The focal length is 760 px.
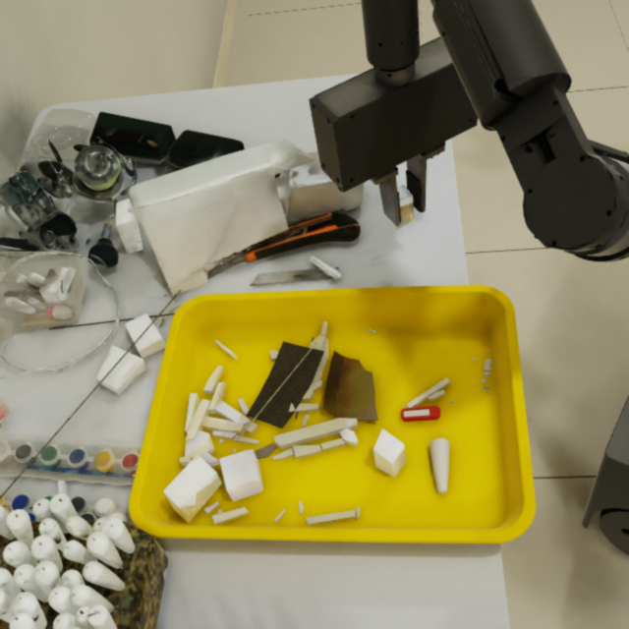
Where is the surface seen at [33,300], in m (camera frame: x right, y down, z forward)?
(-0.330, -0.017, 0.892)

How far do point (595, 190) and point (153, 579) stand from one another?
467 millimetres

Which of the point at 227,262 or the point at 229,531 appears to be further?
the point at 227,262

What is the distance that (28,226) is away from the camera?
0.926m

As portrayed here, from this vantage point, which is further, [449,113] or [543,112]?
[449,113]

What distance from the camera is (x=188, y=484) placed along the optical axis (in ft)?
2.268

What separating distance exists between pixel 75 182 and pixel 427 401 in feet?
1.711

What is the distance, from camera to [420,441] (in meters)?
0.723

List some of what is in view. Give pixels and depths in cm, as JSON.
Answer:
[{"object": "large white foam block", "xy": [180, 204], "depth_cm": 87.3}, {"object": "paint pot strip", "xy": [100, 461], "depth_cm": 73.7}, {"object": "foam offcut", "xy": [206, 444], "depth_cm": 74.5}]

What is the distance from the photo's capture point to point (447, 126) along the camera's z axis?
0.730 metres

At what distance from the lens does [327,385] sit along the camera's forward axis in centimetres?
76.2

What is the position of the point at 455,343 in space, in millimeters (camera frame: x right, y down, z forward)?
(147, 30, 788)

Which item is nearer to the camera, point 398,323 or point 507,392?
point 507,392

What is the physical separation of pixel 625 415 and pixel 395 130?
0.725m

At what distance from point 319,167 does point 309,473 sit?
0.379 m

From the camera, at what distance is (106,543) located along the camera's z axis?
0.586 m

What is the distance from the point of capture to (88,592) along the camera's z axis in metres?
0.575

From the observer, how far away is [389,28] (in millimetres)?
623
